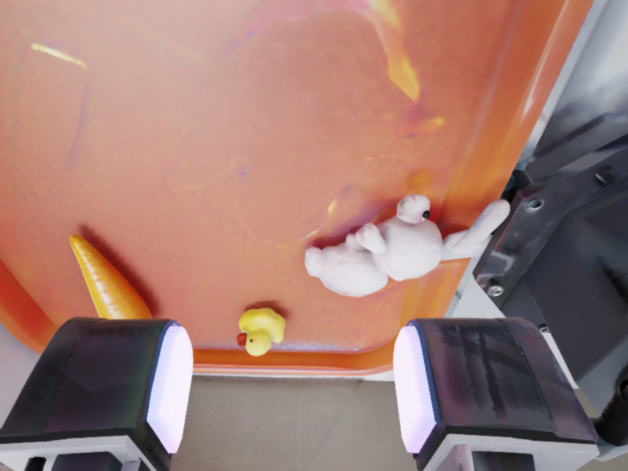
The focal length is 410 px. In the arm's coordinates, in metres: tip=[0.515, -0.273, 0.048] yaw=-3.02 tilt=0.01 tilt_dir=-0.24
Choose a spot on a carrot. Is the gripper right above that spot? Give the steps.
Carrot: at (111, 298)
Going straight down, the gripper lands at: (298, 124)
Error right in the picture ≈ -0.112 m
Error up in the picture ≈ -0.104 m
Picture right, in the arm's axes = (cos(yaw), sin(yaw)) = (cos(-3.02), sin(-3.02)) = (-0.993, -0.121)
Picture up, in the arm's axes = (-sin(yaw), cos(yaw)) = (0.121, -0.993)
Move = error right · picture right + error up · picture up = -0.112 · (-0.993, -0.121) + (-0.104) · (0.121, -0.993) = (0.099, 0.117) m
Target = tip + move = (0.515, -0.273) + (0.099, 0.117) = (0.614, -0.156) m
Distance to move = √(0.099² + 0.117²) = 0.153 m
Lined up (within 0.02 m)? 0.153 ≥ 0.02, so no
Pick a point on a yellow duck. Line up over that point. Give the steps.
Yellow duck: at (260, 335)
Going straight down, the gripper lands at: (298, 124)
Error right in the picture ≈ -0.026 m
Error up in the picture ≈ -0.142 m
Picture right, in the arm's axes = (cos(yaw), sin(yaw)) = (cos(-3.02), sin(-3.02)) = (-0.993, -0.121)
Picture up, in the arm's axes = (-sin(yaw), cos(yaw)) = (0.121, -0.993)
Move = error right · picture right + error up · picture up = -0.026 · (-0.993, -0.121) + (-0.142) · (0.121, -0.993) = (0.009, 0.144) m
Target = tip + move = (0.515, -0.273) + (0.009, 0.144) = (0.524, -0.129) m
Distance to move = √(0.009² + 0.144²) = 0.144 m
Lined up to begin with (within 0.02 m)? 0.144 ≥ 0.02, so no
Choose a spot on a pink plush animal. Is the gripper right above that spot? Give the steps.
Pink plush animal: at (378, 258)
Going straight down, the gripper lands at: (298, 124)
Error right in the picture ≈ 0.042 m
Error up in the picture ≈ -0.064 m
Picture right, in the arm's axes = (cos(yaw), sin(yaw)) = (cos(-3.02), sin(-3.02)) = (-0.993, -0.121)
Picture up, in the arm's axes = (-sin(yaw), cos(yaw)) = (0.121, -0.993)
Move = error right · picture right + error up · picture up = 0.042 · (-0.993, -0.121) + (-0.064) · (0.121, -0.993) = (-0.049, 0.058) m
Target = tip + move = (0.515, -0.273) + (-0.049, 0.058) = (0.466, -0.215) m
Distance to move = √((-0.049)² + 0.058²) = 0.076 m
Lined up (within 0.02 m)? 0.076 ≥ 0.02, so no
